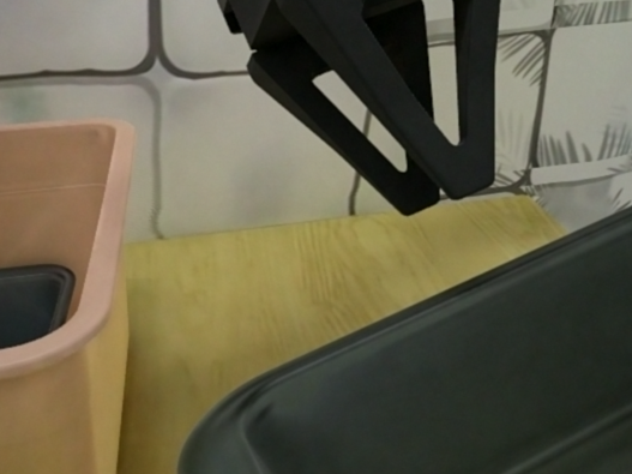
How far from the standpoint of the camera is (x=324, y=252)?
744 millimetres

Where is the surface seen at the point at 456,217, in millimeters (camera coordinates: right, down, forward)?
(152, -21, 800)

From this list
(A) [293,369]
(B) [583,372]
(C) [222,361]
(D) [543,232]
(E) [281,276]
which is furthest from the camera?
(D) [543,232]

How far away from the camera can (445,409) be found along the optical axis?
0.765 feet

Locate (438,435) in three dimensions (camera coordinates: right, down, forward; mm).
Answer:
(38, 61, 233)

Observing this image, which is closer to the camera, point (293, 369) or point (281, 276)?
point (293, 369)

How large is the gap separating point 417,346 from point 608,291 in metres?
0.070

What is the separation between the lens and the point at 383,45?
26.2cm

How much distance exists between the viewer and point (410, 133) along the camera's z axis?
208 millimetres

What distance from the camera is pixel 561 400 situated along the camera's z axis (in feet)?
0.797

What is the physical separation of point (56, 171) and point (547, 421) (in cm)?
45.3

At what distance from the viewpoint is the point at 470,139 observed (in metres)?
0.214

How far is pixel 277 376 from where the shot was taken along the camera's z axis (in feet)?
0.728

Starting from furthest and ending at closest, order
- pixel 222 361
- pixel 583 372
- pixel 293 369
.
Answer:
pixel 222 361, pixel 583 372, pixel 293 369

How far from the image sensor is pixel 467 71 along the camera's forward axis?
21.2cm

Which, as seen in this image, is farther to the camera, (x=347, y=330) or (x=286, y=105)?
(x=347, y=330)

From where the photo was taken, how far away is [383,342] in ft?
0.748

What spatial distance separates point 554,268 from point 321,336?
38.9cm

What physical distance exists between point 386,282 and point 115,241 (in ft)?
1.121

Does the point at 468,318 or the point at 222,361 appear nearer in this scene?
the point at 468,318

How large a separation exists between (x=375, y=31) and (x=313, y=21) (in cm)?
7.2

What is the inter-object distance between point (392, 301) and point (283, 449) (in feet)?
1.473

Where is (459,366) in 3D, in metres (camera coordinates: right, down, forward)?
(0.045, 0.040, 0.234)
